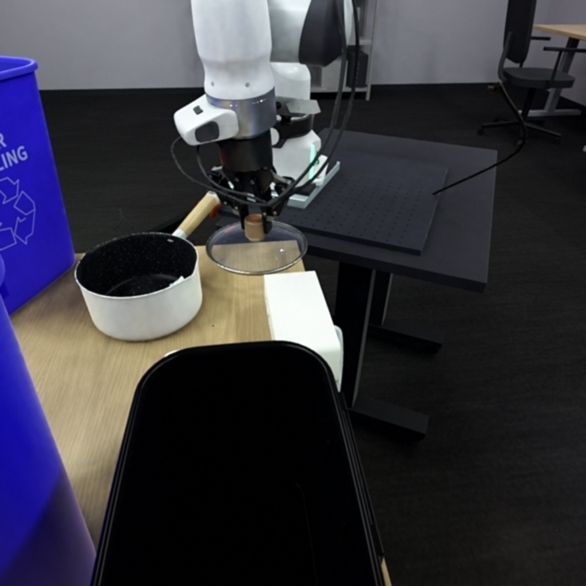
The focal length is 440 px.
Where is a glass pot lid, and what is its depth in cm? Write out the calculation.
Position in the image: (251, 258)
Opposite edges: (205, 244), (307, 244)
Span in the image = 307 - 205 = 102 px
Physical span ~ 17.1 cm
Distance from the camera = focal length * physical span / span in the image = 440 * 17.1 / 102 = 73.8 cm
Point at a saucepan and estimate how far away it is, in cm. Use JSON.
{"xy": [109, 272], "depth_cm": 67.2}
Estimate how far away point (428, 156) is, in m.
1.203
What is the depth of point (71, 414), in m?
0.504
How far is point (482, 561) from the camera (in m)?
1.054
